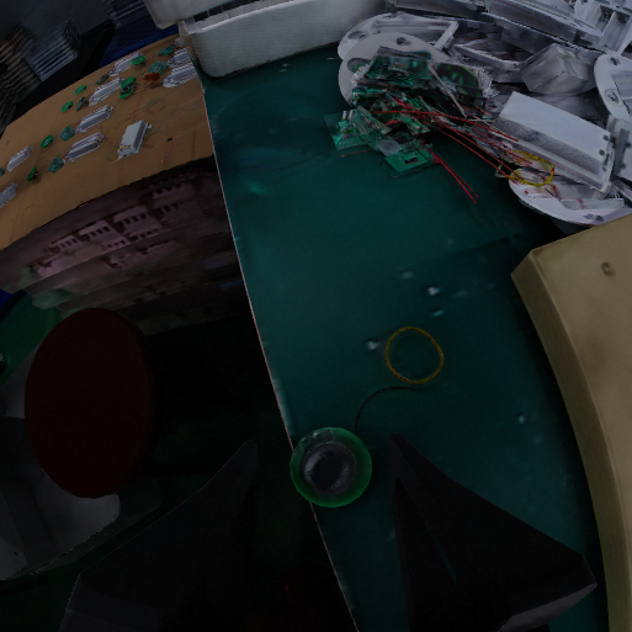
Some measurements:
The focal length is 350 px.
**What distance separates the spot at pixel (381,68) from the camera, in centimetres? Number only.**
14.6

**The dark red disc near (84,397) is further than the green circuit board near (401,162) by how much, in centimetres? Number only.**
28.2

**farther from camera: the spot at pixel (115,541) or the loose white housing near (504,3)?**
spot at pixel (115,541)

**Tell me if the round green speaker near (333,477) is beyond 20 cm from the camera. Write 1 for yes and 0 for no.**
0

